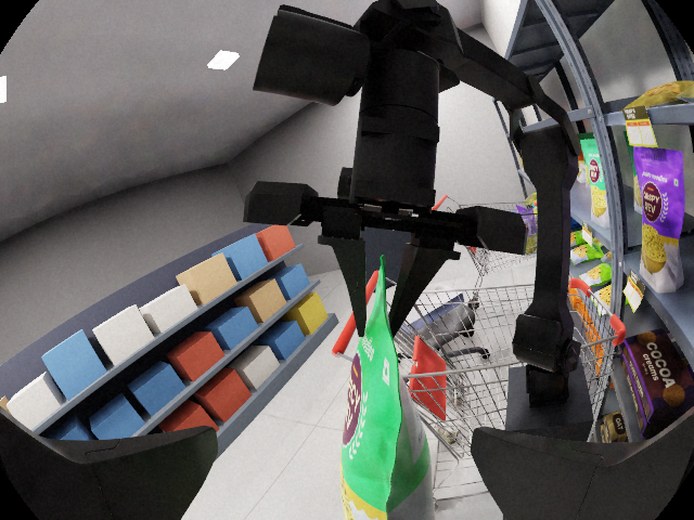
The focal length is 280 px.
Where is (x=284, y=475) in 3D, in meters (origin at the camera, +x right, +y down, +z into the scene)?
(-0.352, 1.216, 1.215)

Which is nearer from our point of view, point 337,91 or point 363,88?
point 337,91

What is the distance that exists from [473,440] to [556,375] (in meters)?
0.342

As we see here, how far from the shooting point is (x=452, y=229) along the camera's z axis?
181mm

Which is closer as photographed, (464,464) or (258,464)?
(464,464)

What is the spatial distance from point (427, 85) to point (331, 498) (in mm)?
1531

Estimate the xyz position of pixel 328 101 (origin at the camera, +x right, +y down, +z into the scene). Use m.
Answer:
(-0.012, -0.101, 0.157)

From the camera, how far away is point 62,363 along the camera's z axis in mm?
864

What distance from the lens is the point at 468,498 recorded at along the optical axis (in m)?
0.760

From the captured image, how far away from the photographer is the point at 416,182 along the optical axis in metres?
0.159

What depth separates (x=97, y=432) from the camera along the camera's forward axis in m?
0.900

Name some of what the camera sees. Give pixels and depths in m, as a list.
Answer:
- wire shopping cart (429, 381): 0.733 m
- purple snack bag (655, 264): 0.317 m
- green snack bag (374, 410): 0.129 m
- price tag (632, 134): 0.290 m

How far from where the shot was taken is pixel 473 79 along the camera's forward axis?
0.722 feet

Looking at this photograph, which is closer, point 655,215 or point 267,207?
point 267,207

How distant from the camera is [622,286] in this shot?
51.2cm

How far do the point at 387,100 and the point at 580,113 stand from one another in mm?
760

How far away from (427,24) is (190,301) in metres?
1.975

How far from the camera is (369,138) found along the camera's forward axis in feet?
0.531
